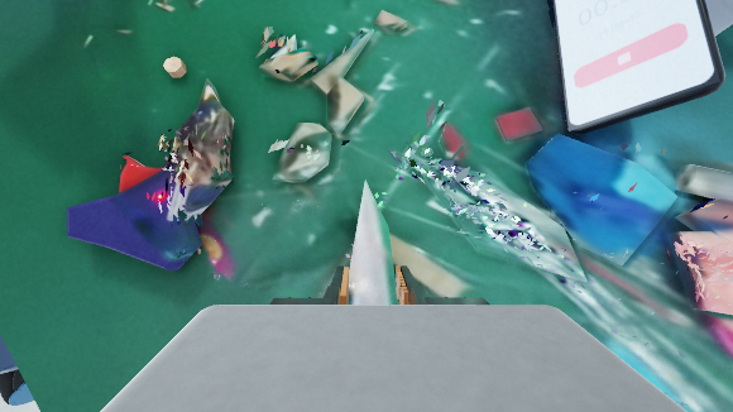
Q: please estimate depth for the beige angular chunk at (282, 70)
Tell me briefly.
A: The beige angular chunk at (282, 70) sits about 24.7 centimetres away.
Q: Along the viewing direction, how far away is the spot at (349, 139)? Tell me briefly.
A: Approximately 24.4 centimetres.
Q: What is the depth value of the blue faceted block at (602, 197)? Tell me briefly.
A: Estimated at 23.2 centimetres.
Q: Give the depth of the spot at (387, 142) relative to the camera. Tell me briefly.
A: I'd estimate 24.5 centimetres.
Q: distance camera the pink angular slab at (718, 271)
Tell me briefly.
A: About 19.7 centimetres from the camera.
Q: Along the viewing direction, how far away is the smartphone at (616, 53)? Tell me briefly.
A: Its depth is about 22.6 centimetres.
Q: The spot at (595, 370) vs the spot at (223, 78): is the first one nearer the camera?
A: Yes.
